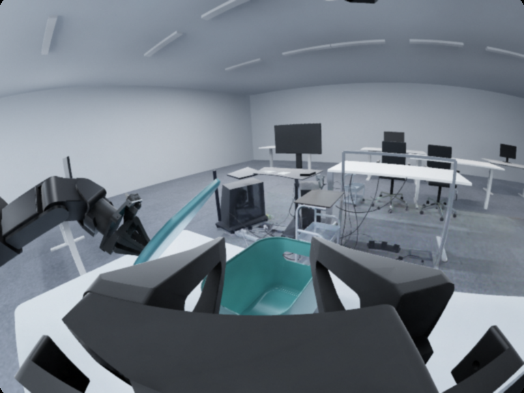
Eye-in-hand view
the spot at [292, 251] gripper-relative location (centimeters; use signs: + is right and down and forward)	[+6.8, +23.0, +33.3]
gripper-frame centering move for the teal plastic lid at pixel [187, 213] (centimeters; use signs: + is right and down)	[-9.9, +4.9]
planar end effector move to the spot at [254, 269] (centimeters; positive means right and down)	[-2.2, +26.5]
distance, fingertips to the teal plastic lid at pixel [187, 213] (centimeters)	18.8
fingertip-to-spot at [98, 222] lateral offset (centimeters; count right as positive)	-29.2
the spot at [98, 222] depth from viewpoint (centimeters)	32.0
